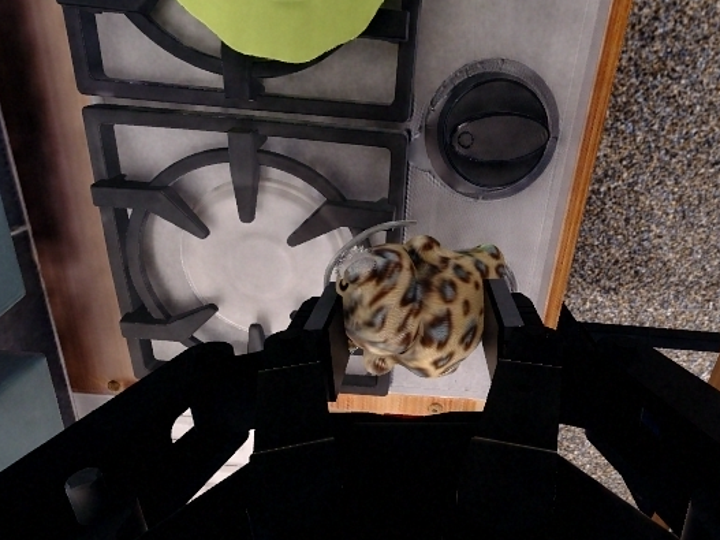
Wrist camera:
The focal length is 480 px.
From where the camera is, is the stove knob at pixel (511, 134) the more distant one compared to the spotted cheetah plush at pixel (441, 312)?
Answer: Yes
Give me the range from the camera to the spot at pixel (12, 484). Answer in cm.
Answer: 7.9 cm
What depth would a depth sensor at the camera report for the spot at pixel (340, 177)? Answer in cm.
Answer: 22.3 cm
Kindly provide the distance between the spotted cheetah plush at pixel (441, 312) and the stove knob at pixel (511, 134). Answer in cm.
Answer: 8.8 cm
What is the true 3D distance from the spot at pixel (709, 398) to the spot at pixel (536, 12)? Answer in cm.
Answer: 16.7 cm
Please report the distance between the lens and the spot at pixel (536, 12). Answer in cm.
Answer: 19.1 cm
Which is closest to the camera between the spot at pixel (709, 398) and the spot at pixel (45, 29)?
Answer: The spot at pixel (709, 398)
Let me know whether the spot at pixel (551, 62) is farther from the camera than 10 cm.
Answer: Yes
